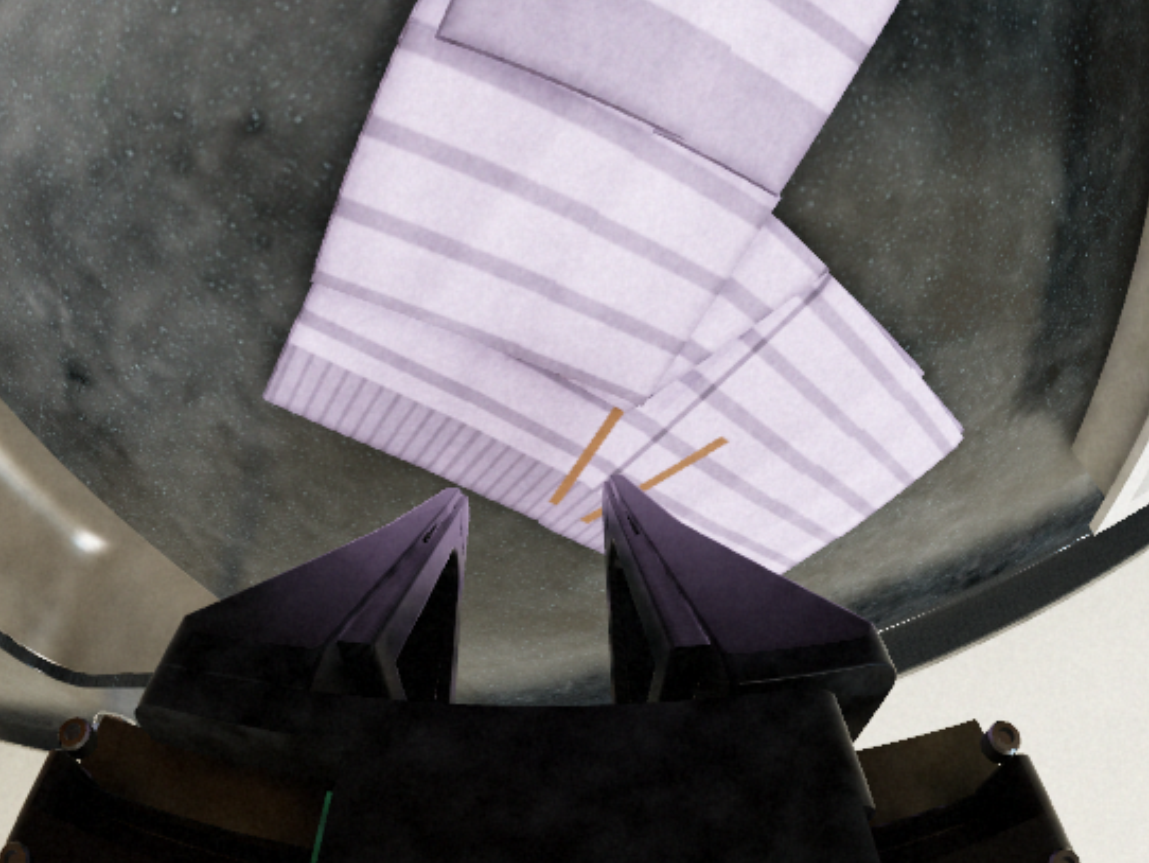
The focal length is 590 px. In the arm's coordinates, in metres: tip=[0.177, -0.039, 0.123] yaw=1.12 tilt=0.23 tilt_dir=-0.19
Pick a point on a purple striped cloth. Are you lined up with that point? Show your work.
Purple striped cloth: at (613, 134)
Going straight down, the gripper lands at: (528, 315)
Gap right in the picture ≈ 0.023 m
Gap up in the picture ≈ 0.058 m
Picture right, in the arm's axes = (cos(yaw), sin(yaw)) = (cos(1.12), sin(1.12)) = (0.436, 0.900)
Picture up, in the arm's axes = (-sin(yaw), cos(yaw)) = (-0.900, 0.436)
Move = gap right · picture right + gap up · picture up = 0.023 · (0.436, 0.900) + 0.058 · (-0.900, 0.436) = (-0.042, 0.046) m
Goal = tip + move = (0.177, -0.039) + (-0.042, 0.046) = (0.135, 0.007) m
Distance to move = √((-0.042)² + 0.046²) = 0.062 m
Lined up (within 0.02 m)? 0.062 ≥ 0.02, so no
